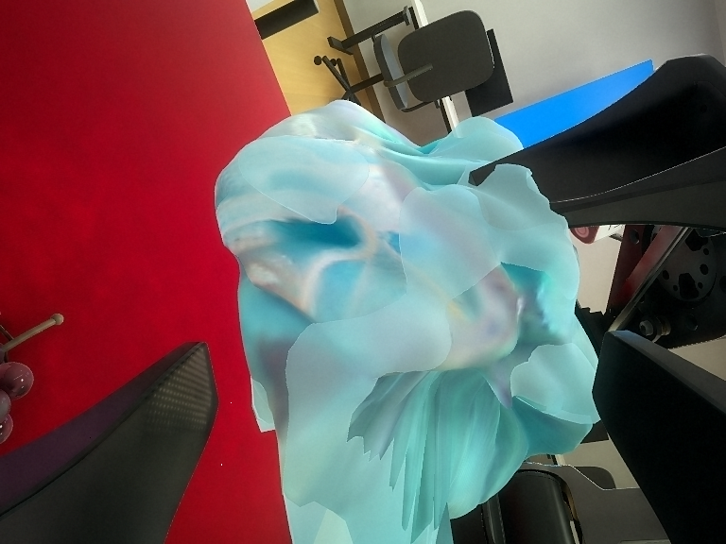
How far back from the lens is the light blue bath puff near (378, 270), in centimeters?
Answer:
11.6 cm
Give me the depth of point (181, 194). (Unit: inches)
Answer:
14.9 in
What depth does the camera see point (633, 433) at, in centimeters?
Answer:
10.2 cm
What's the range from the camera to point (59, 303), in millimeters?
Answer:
258 mm
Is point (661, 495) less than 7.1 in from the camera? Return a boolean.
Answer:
true
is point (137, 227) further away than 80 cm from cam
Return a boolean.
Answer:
false
